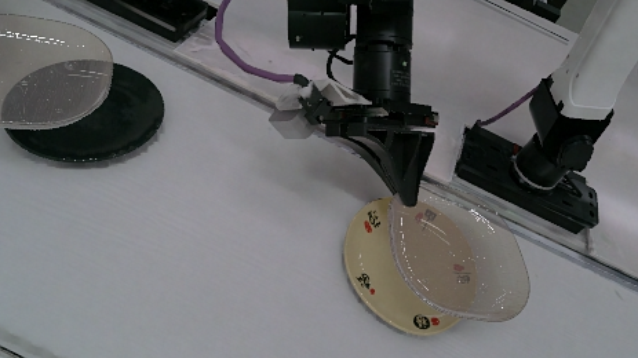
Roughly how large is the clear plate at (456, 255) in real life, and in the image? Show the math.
True size ≈ 14.5 cm
Edge pixels: (433, 184), (478, 320)
Size in the image = √((478 − 433)² + (320 − 184)²) = 143 px
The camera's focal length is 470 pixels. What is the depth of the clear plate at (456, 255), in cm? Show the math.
Distance from the camera = focal length × true size / size in the image = 470 × 14.5 / 143 = 47.7 cm
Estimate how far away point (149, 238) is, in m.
0.457
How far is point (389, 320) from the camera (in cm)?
46.1
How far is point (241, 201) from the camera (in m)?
0.516
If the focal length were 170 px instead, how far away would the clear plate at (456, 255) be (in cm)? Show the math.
Distance from the camera = focal length × true size / size in the image = 170 × 14.5 / 143 = 17.2 cm
